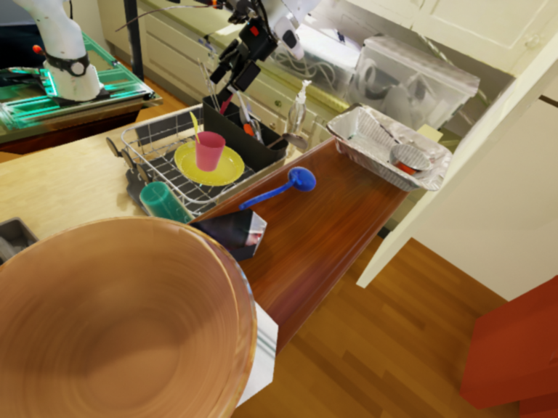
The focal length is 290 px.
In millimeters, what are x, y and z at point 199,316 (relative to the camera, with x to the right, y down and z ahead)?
(-112, 151, 411)

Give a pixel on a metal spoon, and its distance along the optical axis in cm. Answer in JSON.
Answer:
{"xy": [302, 141], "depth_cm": 78.6}

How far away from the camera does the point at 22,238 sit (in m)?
0.63

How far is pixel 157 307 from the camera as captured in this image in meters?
0.42

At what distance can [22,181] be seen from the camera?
0.72 metres

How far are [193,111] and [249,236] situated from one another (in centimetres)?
55.4

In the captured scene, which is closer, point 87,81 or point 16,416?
point 16,416

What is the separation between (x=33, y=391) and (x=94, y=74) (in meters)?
1.07

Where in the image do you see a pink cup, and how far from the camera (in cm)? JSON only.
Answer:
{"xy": [208, 162], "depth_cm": 75.1}

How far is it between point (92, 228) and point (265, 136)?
1.958 ft

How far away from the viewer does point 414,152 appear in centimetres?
87.9

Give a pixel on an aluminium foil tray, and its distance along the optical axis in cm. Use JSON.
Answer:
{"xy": [360, 139], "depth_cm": 93.1}

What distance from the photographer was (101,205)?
0.73 m

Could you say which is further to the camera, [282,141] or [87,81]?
[87,81]

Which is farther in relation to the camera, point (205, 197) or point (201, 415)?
point (205, 197)

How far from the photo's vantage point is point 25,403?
0.985ft

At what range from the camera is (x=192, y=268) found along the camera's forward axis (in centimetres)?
41.7

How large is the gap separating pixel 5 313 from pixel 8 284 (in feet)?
0.10

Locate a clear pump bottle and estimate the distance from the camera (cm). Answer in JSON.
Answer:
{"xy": [298, 109], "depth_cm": 89.5}

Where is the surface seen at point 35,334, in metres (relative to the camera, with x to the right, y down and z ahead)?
(-0.280, 0.145, 0.338)

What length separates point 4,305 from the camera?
311mm

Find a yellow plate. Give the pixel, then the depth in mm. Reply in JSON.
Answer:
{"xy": [231, 172], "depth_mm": 814}
